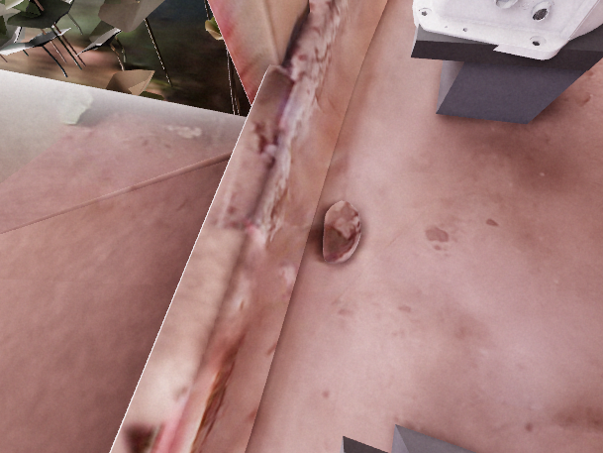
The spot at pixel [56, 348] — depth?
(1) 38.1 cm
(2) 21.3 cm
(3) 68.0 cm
(1)
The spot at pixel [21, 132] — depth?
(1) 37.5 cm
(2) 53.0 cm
(2)
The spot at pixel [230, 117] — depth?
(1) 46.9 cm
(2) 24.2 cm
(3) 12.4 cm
(1)
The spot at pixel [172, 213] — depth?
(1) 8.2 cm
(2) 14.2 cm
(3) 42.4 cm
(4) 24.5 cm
(3)
